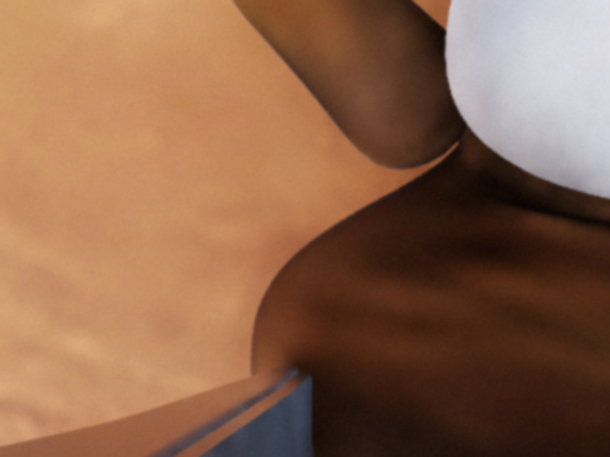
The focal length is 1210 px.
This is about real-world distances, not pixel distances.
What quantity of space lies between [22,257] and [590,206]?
72 mm

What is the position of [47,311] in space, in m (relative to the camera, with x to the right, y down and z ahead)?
(-0.028, 0.009, 0.137)

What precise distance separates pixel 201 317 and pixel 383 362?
0.048 metres

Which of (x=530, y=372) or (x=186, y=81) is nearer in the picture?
(x=530, y=372)

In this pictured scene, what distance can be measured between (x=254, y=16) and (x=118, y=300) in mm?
52

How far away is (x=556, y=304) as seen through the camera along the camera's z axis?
8.7 cm

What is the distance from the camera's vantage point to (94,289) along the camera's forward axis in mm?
136

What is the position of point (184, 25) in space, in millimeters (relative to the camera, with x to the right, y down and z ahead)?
(-13, -21, 129)

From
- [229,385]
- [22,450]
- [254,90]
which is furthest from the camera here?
[254,90]

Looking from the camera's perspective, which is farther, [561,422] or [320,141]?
[320,141]

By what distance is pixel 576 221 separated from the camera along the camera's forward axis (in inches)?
3.44

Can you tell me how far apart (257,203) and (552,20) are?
0.210ft

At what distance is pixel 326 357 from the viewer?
0.092 meters

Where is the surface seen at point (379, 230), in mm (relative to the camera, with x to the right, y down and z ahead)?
(6, 0, 92)

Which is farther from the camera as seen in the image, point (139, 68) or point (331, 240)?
point (139, 68)

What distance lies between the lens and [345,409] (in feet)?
0.303

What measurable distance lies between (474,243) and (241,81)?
0.048m

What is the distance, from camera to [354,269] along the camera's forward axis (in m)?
0.092

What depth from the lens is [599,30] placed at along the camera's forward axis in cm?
7.0

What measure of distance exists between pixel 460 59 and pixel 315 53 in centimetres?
1.6

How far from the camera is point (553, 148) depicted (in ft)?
0.248

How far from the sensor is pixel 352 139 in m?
0.095

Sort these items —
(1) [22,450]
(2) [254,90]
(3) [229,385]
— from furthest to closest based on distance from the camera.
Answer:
(2) [254,90] → (3) [229,385] → (1) [22,450]
